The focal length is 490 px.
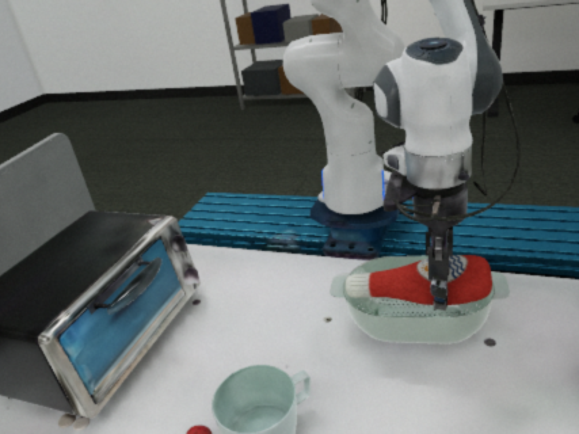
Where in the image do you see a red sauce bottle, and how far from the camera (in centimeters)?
[376, 285], 78.9 centimeters

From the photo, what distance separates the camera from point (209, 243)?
53.50 inches

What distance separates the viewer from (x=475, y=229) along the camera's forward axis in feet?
3.84

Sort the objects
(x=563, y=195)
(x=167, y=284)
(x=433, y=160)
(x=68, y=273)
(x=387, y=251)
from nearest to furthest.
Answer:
(x=433, y=160), (x=68, y=273), (x=167, y=284), (x=387, y=251), (x=563, y=195)

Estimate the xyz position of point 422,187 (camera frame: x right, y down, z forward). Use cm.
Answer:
(18.5, -4.0, 67.7)

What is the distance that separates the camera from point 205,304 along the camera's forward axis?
106.8 centimetres

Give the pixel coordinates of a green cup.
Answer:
(247, 400)

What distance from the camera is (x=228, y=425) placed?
77.4 cm

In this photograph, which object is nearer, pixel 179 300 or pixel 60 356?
pixel 60 356

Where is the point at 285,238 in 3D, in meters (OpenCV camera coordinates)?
(-0.010, 0.054, 1.260)

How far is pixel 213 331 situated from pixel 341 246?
1.209ft

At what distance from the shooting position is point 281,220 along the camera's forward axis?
4.403 ft

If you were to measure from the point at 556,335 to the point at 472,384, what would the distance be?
0.19m

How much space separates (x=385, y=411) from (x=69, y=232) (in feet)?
2.32

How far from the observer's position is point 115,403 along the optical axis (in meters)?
0.86

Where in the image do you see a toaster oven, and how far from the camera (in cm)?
(86, 303), 80.0 cm

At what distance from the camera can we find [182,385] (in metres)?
0.88

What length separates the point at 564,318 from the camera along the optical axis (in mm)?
886

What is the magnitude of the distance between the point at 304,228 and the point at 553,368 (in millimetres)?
667

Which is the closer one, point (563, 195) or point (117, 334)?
point (117, 334)
